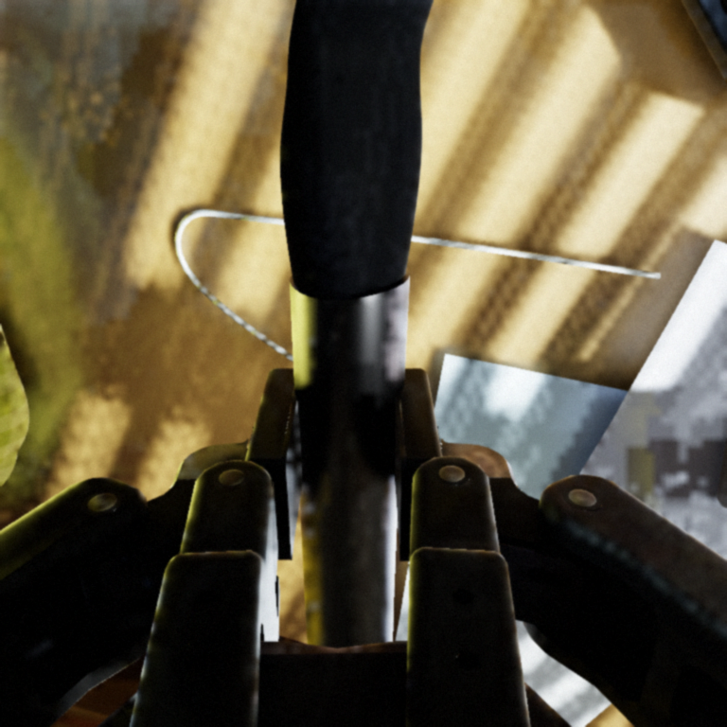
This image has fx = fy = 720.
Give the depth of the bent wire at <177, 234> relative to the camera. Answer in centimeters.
23.0 centimeters

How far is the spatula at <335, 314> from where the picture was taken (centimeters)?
12.3 centimeters

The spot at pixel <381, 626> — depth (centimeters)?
17.4 centimeters

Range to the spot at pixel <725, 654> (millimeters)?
84 millimeters

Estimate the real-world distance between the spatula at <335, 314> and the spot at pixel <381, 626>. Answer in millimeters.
89 millimeters

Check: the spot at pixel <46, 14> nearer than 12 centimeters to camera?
No

